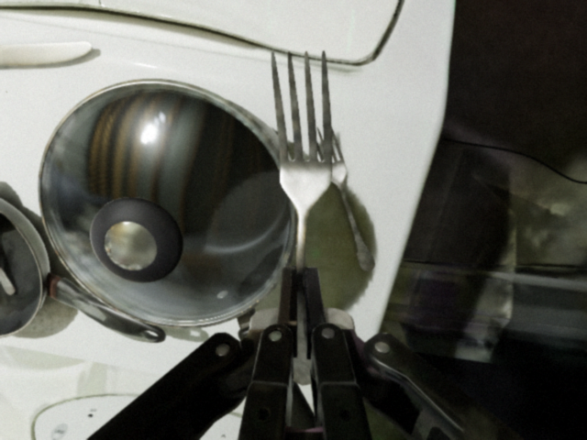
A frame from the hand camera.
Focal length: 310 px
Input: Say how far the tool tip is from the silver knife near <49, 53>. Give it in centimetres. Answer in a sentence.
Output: I estimate 35.8 cm.
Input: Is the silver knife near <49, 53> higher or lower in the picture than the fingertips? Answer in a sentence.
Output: The silver knife near <49, 53> is higher in the picture.
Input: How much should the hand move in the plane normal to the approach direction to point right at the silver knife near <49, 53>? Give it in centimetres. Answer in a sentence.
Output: Aligning the claw with the silver knife near <49, 53> in the gripper's frame takes 25.1 cm to the left and 9.1 cm up.
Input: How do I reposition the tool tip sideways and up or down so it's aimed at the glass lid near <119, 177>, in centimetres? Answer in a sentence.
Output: Go 11.7 cm to the left and 2.6 cm up.
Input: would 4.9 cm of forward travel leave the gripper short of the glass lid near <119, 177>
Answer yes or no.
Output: Yes.
